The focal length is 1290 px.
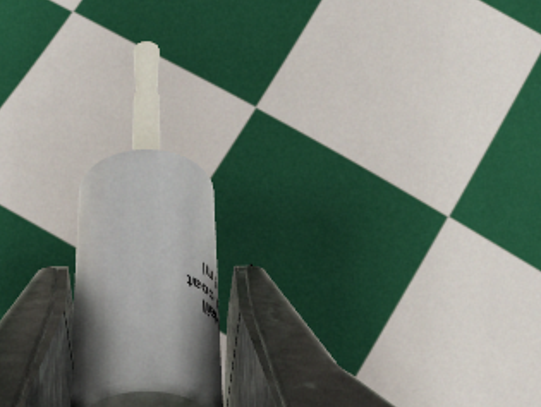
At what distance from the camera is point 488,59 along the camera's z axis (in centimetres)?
22.4

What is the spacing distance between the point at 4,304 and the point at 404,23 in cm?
8.3

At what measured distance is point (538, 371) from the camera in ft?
0.690

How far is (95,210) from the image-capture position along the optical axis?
142mm

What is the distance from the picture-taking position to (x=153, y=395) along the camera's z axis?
0.127 meters

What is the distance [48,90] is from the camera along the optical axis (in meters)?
0.218

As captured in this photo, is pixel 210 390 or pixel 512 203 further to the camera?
pixel 512 203

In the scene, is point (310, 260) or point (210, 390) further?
point (310, 260)

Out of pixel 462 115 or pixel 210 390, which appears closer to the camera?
pixel 210 390

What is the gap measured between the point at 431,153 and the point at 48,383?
0.118m

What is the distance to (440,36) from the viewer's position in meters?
0.225

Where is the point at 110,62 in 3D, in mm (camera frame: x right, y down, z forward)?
(-27, -24, 220)

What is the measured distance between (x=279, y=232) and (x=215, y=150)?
0.018 metres

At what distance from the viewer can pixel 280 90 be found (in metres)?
0.220

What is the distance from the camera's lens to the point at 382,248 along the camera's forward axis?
214 millimetres

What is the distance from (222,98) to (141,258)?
87 mm

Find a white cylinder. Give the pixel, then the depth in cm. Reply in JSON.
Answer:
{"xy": [164, 306], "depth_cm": 13.2}

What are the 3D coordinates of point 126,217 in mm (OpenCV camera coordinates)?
(-16, 2, 139)
